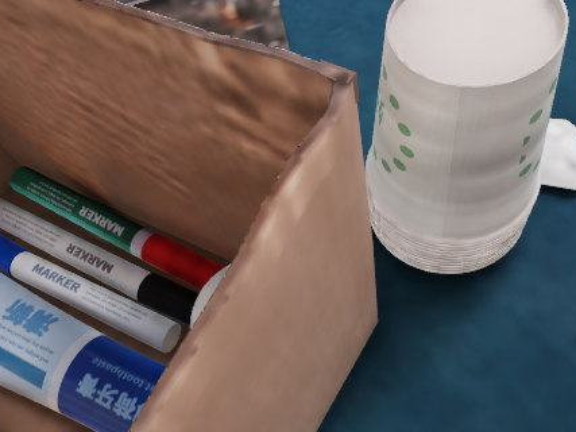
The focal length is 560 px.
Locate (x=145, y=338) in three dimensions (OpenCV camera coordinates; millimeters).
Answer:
(-65, 55, 252)

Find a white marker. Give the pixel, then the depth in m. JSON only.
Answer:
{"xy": [80, 296], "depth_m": 0.264}

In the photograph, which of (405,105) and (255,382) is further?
(405,105)

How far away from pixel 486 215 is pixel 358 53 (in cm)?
15.3

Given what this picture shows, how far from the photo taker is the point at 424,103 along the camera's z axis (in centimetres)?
17.5

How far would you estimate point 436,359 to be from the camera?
0.24 metres

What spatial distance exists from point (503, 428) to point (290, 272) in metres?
0.15

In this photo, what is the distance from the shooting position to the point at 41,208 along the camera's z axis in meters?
0.31

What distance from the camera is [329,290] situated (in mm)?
160

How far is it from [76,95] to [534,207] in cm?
20.8

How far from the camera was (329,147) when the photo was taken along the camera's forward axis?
11.5 cm

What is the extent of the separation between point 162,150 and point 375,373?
13.1cm

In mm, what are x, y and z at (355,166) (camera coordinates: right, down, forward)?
(16, -12, 134)

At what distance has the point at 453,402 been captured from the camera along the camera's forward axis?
232 millimetres

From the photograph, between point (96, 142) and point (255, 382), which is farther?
point (96, 142)

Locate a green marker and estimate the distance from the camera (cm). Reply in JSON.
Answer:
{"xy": [33, 188], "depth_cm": 30.1}

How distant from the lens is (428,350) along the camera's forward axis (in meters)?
0.24

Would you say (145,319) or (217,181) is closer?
(217,181)

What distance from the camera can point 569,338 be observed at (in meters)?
0.24
